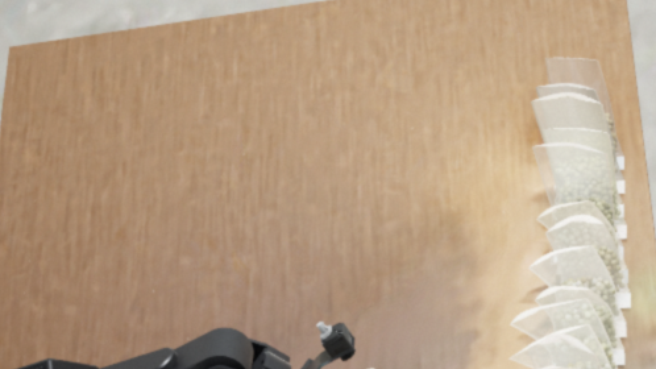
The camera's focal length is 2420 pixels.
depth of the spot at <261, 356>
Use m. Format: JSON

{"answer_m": 2.47}

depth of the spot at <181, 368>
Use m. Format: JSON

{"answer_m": 2.44}

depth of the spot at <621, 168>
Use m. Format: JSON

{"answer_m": 2.85}

